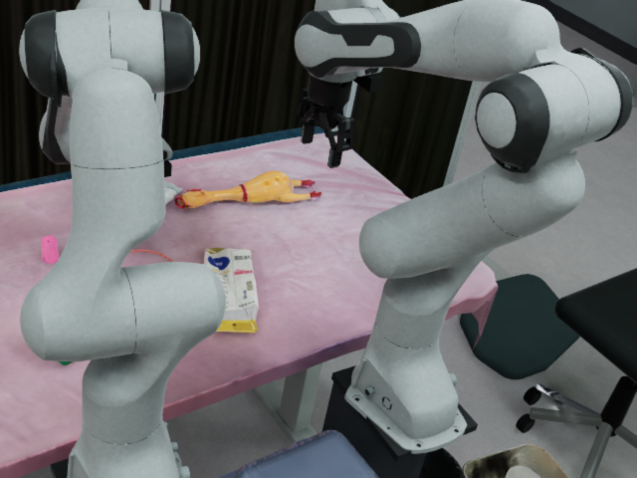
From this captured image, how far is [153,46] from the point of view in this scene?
3.573ft

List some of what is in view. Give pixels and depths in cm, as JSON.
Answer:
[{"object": "small bright pink cylinder", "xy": [47, 241], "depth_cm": 169.6}, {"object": "yellow rubber chicken", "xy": [264, 183], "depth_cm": 195.8}]

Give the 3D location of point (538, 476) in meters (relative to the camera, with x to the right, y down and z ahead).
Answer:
(0.537, 0.579, 2.180)

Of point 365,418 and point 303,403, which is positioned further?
point 303,403

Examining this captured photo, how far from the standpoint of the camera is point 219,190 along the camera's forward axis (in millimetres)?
1954

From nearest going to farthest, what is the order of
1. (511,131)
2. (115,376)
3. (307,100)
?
(511,131) → (115,376) → (307,100)

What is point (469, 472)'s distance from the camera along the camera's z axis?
2122 mm

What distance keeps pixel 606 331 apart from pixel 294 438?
0.851 metres

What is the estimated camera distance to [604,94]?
1.096m

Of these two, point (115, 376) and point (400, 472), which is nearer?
point (115, 376)

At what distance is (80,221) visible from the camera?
41.86 inches

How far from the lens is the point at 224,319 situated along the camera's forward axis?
1643mm

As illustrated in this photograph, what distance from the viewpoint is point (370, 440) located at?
5.047 feet

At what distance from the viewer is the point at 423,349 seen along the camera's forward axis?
1.462m

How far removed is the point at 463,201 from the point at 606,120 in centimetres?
22.2

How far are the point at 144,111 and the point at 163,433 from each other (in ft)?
1.578

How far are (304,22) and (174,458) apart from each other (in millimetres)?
671

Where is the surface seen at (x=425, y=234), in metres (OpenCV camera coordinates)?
(0.153, -0.006, 1.282)
